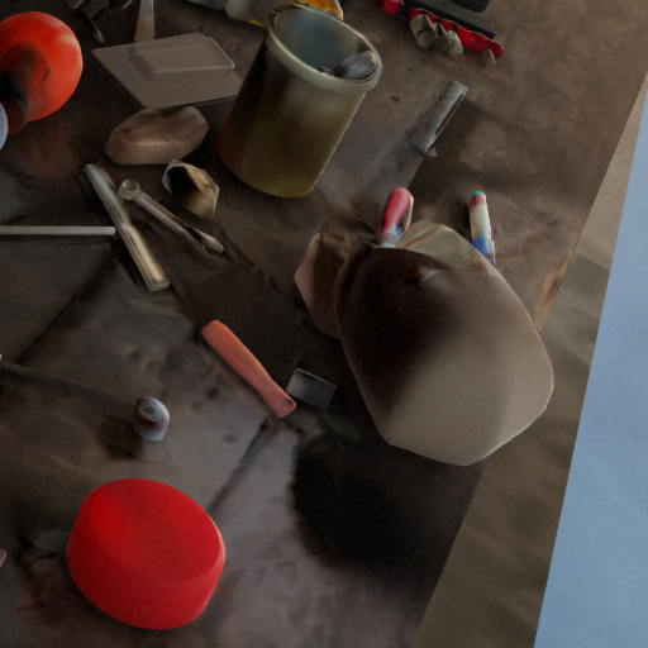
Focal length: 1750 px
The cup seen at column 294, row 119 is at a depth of 147 cm.
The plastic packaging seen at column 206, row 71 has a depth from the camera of 161 cm.
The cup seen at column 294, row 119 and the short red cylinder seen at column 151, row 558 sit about 50 cm from each other.
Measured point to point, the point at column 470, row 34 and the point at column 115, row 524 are 96 cm apart.
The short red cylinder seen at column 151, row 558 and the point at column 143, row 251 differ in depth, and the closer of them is the short red cylinder seen at column 151, row 558.
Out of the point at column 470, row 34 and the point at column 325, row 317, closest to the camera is the point at column 325, row 317.
